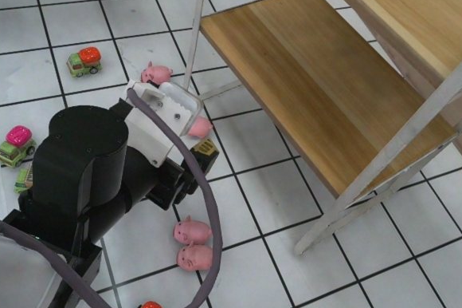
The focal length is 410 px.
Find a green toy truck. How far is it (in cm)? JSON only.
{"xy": [79, 62], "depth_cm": 61.0}
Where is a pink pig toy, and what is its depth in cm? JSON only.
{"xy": [200, 236], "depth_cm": 51.1}
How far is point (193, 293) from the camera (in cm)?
49.8
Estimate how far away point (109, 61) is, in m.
0.658
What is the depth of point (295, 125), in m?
0.452
